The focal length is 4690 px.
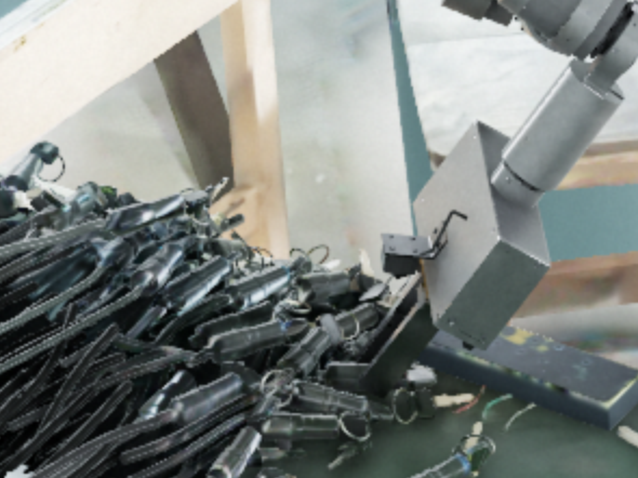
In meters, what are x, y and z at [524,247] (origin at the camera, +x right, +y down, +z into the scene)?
(0.142, 0.006, 3.257)

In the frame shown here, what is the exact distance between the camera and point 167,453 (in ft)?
10.847

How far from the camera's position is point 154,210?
3.397 meters

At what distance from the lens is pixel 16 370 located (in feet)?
11.000

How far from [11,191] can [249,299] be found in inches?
8.20

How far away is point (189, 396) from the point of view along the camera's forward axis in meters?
3.311

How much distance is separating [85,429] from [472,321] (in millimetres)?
281

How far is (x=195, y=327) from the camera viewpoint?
3388 millimetres

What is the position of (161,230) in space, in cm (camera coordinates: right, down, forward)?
(-11.5, -0.6, 342.8)

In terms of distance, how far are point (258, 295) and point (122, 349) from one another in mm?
112

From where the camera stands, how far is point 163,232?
342.9 centimetres

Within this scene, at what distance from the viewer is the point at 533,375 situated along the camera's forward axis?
337.9 cm

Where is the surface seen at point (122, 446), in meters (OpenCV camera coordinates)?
(-0.138, 0.146, 3.296)

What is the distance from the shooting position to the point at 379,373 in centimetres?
337.4

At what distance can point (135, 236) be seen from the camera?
11.152ft
